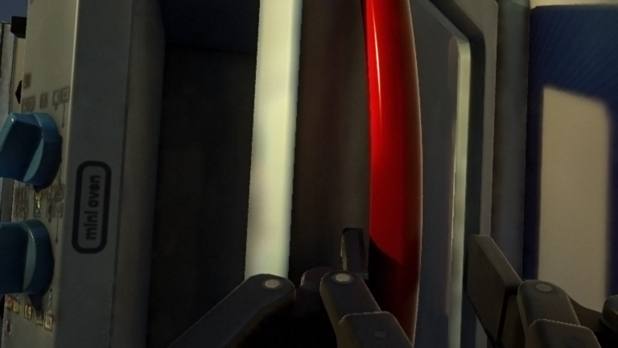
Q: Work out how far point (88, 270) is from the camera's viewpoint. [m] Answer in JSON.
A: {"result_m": 0.249}
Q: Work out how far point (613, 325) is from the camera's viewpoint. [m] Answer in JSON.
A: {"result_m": 0.111}
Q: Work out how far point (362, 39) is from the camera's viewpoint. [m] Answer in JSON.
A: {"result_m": 0.188}
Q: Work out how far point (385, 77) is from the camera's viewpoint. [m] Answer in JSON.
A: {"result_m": 0.159}
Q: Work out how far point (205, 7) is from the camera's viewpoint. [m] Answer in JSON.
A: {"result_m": 0.418}
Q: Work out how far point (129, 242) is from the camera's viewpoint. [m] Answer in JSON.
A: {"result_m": 0.306}
